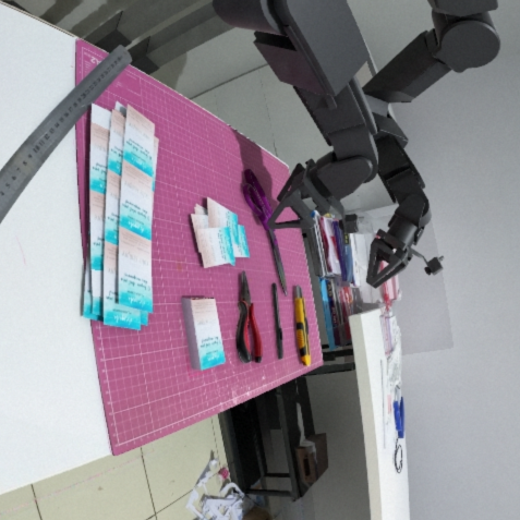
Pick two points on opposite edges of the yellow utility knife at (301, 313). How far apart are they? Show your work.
Real span ~ 15.4 cm
Endpoints: (299, 285), (305, 366)
Span in the image = sqrt((305 - 299)**2 + (366 - 285)**2) = 81 px
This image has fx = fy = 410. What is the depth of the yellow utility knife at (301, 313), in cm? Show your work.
Distance from the camera = focal length * real span / span in the image = 410 * 15.4 / 81 = 78.0 cm
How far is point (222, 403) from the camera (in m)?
0.517
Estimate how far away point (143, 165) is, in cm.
43.3
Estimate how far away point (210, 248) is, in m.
0.534
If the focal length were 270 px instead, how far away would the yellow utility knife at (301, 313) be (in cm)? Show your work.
Distance from the camera = focal length * real span / span in the image = 270 * 15.4 / 81 = 51.3 cm
